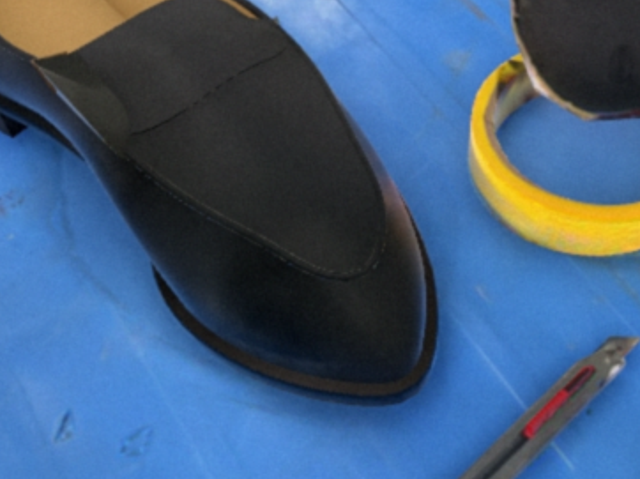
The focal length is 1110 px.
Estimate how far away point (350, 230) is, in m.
0.37
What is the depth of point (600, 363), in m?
0.39
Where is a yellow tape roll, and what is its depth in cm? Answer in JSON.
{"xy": [540, 209], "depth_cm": 41.6}
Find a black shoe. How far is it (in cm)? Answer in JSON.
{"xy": [211, 165], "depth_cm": 38.1}
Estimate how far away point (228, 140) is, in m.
0.39
